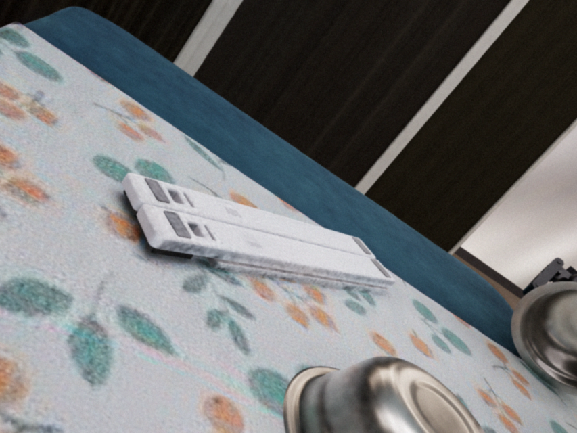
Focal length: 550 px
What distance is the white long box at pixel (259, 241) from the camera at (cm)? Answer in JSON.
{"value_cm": 37.0}
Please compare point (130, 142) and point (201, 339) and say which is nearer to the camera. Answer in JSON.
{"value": "point (201, 339)"}
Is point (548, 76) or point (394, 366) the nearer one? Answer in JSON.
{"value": "point (394, 366)"}
